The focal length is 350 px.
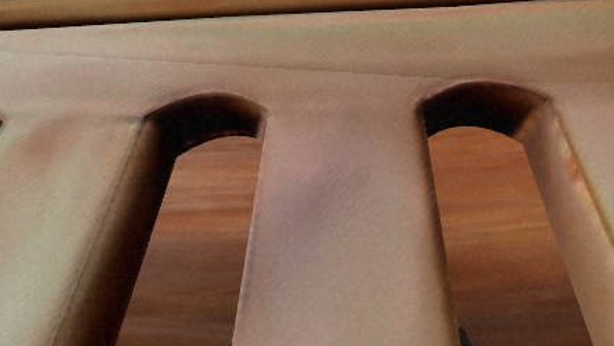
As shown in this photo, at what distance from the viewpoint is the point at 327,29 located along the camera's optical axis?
0.232 meters

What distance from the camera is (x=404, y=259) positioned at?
0.134 metres

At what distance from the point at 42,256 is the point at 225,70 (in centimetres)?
13.2

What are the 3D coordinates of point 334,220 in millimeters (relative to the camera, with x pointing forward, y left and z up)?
(150, -13, -21)

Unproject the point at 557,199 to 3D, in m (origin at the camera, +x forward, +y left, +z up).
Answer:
(0.160, -0.128, -0.013)

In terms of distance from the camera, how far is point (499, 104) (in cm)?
19.4

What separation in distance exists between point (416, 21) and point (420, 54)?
0.035 m

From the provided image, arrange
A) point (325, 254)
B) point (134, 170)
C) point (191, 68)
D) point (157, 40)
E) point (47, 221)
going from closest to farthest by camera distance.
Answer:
1. point (325, 254)
2. point (47, 221)
3. point (134, 170)
4. point (191, 68)
5. point (157, 40)

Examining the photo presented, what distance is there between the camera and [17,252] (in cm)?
16.7

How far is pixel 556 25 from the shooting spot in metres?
0.204

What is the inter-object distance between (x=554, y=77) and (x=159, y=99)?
22.1 cm

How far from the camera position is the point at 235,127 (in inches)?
9.16

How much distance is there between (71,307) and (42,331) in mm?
11

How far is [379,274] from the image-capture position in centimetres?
13.3

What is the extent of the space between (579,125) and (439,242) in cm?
9.8

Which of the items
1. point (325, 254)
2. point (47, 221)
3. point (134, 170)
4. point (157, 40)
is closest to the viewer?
point (325, 254)

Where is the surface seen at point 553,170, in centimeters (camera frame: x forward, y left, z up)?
(16.4, -12.8, 0.2)

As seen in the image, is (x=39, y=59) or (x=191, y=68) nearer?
(x=191, y=68)

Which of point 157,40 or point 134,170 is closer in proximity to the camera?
point 134,170

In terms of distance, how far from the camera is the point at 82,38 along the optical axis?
10.45 inches

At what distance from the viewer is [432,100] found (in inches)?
7.39

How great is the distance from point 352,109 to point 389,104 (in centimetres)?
2.0

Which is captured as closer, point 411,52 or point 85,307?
point 85,307
